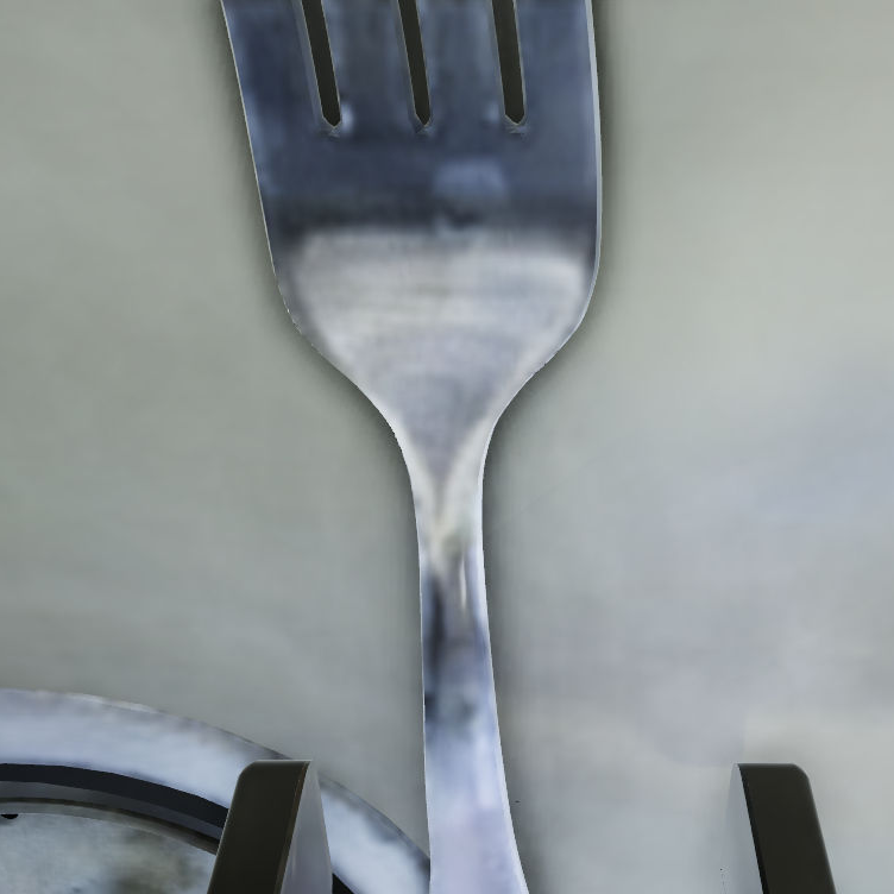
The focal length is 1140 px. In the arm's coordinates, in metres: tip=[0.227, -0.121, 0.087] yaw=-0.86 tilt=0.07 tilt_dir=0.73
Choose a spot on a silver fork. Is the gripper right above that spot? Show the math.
Silver fork: pixel (402, 271)
Going straight down, the gripper lands at: (526, 720)
Error right in the picture ≈ -0.010 m
Error up in the picture ≈ 0.055 m
Picture right, in the arm's axes = (cos(yaw), sin(yaw)) = (cos(-0.86), sin(-0.86)) = (0.652, -0.758)
Picture up, in the arm's axes = (-sin(yaw), cos(yaw)) = (0.758, 0.652)
Move = error right × picture right + error up × picture up = -0.010 × (0.652, -0.758) + 0.055 × (0.758, 0.652) = (0.035, 0.043) m
Goal = tip + move = (0.227, -0.121) + (0.035, 0.043) = (0.262, -0.078) m
Length of the move = √(0.035² + 0.043²) = 0.055 m
Lined up (within 0.02 m)? 0.055 ≥ 0.02, so no
